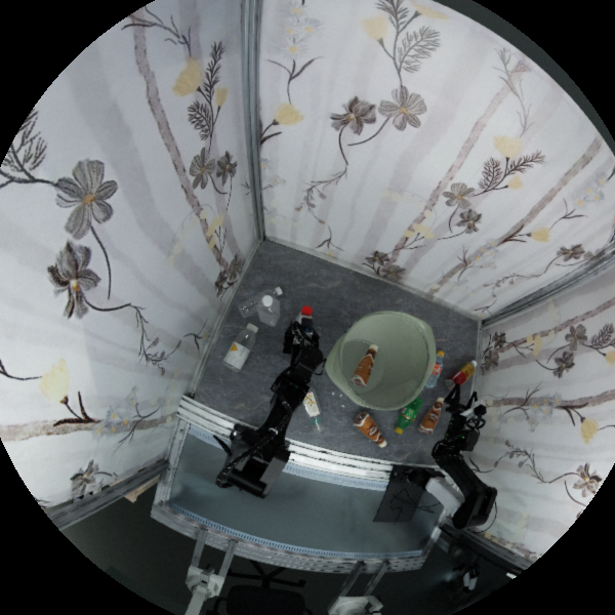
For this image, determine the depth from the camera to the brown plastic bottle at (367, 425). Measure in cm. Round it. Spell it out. seventy-one centimetres
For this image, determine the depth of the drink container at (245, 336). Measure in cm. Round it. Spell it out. seventy-seven centimetres
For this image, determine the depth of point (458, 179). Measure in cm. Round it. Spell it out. forty-seven centimetres
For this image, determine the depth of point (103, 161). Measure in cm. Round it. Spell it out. nineteen centimetres
